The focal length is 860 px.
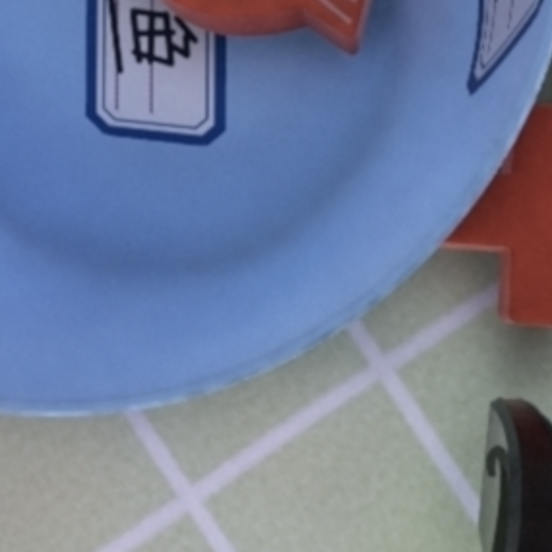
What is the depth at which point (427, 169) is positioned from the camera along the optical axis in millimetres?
118

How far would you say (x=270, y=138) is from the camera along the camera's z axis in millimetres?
141

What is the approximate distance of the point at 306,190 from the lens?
140 mm

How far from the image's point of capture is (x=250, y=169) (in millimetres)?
142

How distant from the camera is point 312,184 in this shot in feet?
0.461

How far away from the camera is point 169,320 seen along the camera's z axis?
0.128m

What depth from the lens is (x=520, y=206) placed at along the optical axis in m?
0.126

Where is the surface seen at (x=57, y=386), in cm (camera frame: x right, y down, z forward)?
(-2.6, 1.3, 10.6)

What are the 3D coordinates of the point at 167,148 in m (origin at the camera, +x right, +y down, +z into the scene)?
(-0.018, -0.021, 0.143)

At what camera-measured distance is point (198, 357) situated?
110 mm

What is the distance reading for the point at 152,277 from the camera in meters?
0.141
